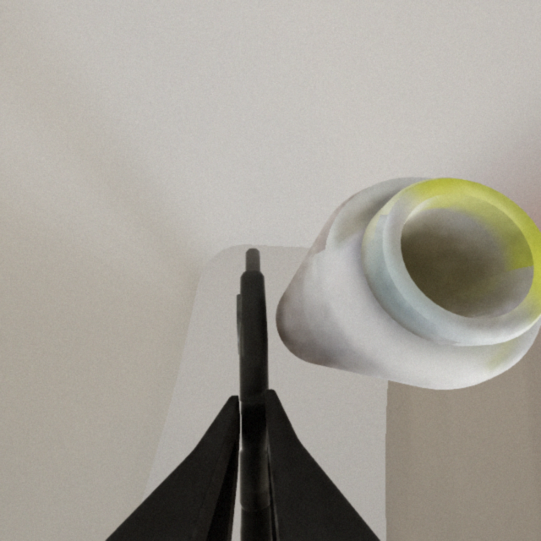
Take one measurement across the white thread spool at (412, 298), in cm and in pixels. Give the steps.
Real size ≈ 3.2 cm
Edge pixels: (394, 381), (439, 177)
Apparent size = √((439 − 394)² + (381 − 177)²) = 209 px
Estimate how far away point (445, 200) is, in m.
0.042
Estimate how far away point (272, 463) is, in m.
0.061
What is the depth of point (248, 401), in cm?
10.4
